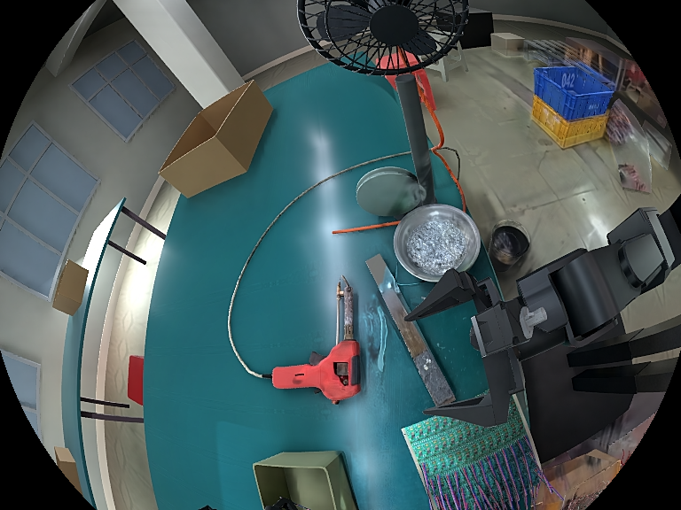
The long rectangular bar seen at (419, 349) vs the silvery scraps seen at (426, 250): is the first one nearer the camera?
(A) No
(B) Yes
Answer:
B
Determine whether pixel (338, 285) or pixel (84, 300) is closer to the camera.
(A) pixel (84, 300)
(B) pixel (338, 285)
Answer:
B
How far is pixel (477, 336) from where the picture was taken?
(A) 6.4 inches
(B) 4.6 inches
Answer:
B
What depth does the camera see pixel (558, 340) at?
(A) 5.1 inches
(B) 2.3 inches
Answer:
A
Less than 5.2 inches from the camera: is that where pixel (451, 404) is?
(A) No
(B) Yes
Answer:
A
